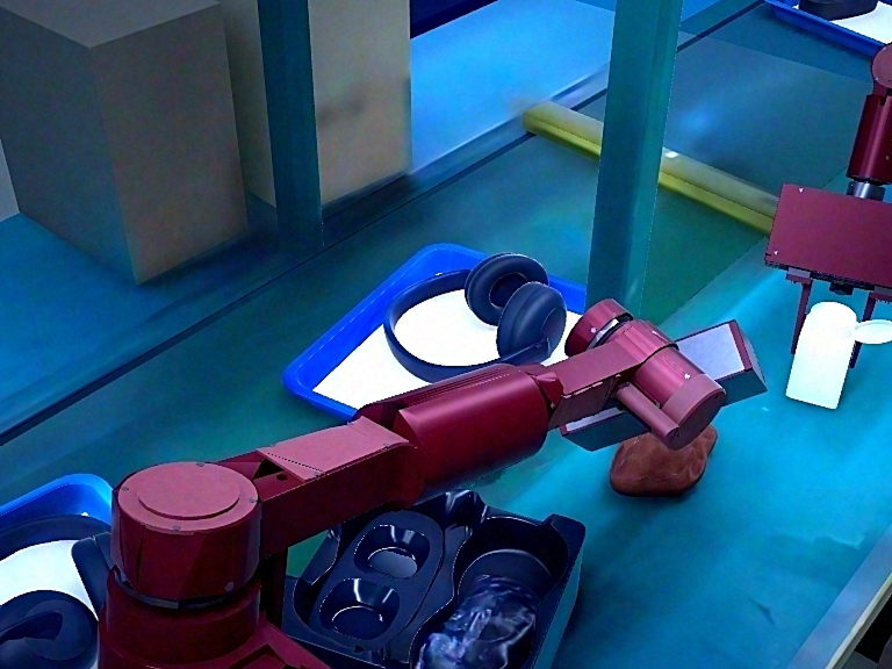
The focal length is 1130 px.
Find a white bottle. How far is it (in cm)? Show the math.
Pixel: (834, 331)
Opposite edges: (821, 406), (854, 312)
Apparent span = sqrt((854 - 821)^2 + (406 - 312)^2) = 100 px
Real span ≈ 10.6 cm
Depth = focal length * real span / apparent span = 1130 * 10.6 / 100 = 119.8 cm
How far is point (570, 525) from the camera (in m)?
0.932
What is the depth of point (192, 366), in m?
1.234
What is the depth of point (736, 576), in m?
0.997
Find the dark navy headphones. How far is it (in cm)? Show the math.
Pixel: (508, 293)
Opposite edges: (384, 333), (564, 299)
Apparent span = sqrt((564 - 384)^2 + (333 - 299)^2) = 183 px
Real span ≈ 19.8 cm
Depth = focal length * real span / apparent span = 1130 * 19.8 / 183 = 122.3 cm
